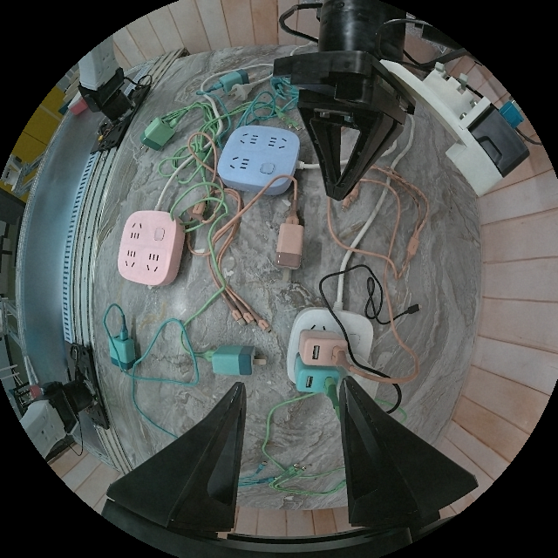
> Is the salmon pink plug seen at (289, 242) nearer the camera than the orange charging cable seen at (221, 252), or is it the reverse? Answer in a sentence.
From the camera's viewpoint, the closer of the salmon pink plug seen at (289, 242) and the orange charging cable seen at (221, 252) is the salmon pink plug.
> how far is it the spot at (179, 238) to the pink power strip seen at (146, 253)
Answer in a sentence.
The real-world distance between the spot at (179, 238) and the pink power strip seen at (146, 253) is approximately 0.050 meters.
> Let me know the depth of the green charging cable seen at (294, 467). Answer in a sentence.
Relative to the camera, the green charging cable seen at (294, 467) sits at a depth of 0.237 meters.
